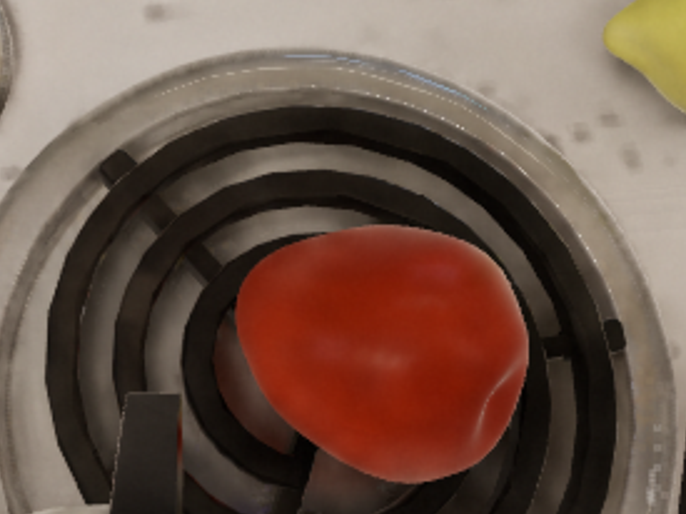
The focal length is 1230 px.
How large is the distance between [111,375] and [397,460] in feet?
0.20

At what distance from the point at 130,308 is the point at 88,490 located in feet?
0.10

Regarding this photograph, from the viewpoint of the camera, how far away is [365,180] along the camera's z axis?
22.1 cm

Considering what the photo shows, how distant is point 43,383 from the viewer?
0.21 metres

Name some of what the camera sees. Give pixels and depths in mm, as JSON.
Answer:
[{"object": "red toy food", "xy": [400, 360], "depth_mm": 175}]

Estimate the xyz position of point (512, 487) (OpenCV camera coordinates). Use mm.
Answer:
(29, 40, 214)

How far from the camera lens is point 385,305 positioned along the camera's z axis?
0.580 feet

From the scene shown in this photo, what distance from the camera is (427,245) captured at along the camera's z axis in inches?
7.33

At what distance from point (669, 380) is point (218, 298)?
84 mm

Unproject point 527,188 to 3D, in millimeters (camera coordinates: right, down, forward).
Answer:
(34, -13, 234)

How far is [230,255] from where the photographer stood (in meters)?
0.23

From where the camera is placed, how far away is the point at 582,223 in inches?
9.16

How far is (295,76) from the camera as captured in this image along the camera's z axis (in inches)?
9.01

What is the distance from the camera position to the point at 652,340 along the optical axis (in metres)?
0.23
